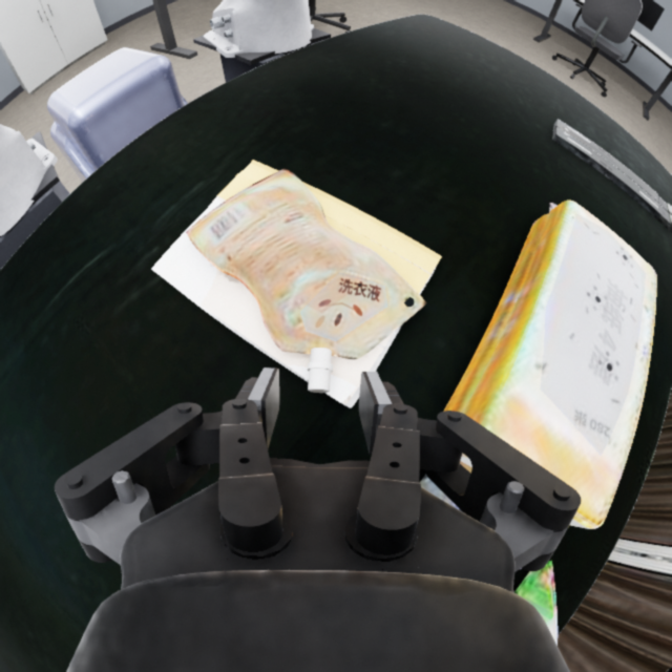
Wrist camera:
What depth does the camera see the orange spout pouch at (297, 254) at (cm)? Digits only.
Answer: 25.2
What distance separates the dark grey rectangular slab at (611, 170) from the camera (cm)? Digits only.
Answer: 35.7
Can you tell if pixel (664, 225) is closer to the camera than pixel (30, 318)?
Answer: no
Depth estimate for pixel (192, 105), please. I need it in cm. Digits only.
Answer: 36.1
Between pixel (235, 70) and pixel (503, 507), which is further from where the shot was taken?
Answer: pixel (235, 70)
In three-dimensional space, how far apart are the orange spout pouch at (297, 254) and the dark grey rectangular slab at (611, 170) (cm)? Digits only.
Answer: 49.7
